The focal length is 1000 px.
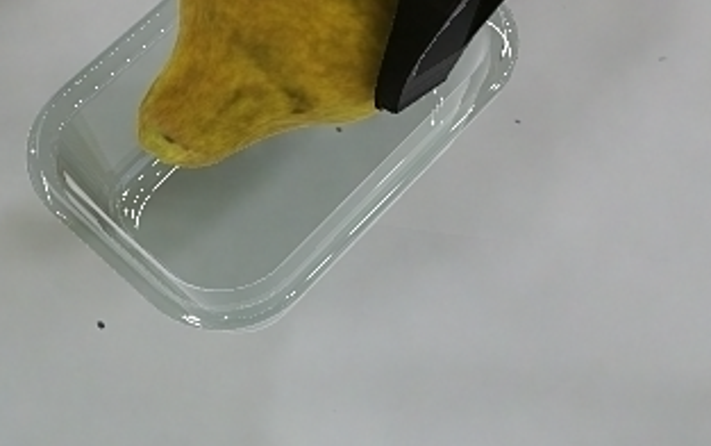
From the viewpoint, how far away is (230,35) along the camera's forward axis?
0.800 ft

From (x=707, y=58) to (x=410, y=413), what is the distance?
16.7cm

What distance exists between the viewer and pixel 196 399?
30.8cm

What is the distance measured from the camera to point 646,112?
35.0 cm

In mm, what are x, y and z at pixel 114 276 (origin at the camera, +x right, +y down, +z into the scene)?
(-79, 17, 325)

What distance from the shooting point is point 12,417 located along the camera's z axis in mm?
306

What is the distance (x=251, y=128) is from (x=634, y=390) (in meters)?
0.14

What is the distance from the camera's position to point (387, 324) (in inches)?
12.52

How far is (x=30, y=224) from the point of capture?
0.33 metres

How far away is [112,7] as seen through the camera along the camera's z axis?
37.0 cm

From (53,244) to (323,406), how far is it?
10.6 centimetres

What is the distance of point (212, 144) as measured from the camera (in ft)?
0.84

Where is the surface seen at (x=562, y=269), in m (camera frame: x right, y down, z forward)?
(0.067, 0.015, 0.326)

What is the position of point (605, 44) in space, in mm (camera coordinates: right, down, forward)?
(89, -64, 362)

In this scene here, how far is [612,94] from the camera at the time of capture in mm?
353

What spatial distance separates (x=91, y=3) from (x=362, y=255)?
0.14m

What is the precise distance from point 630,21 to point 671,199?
0.07 m
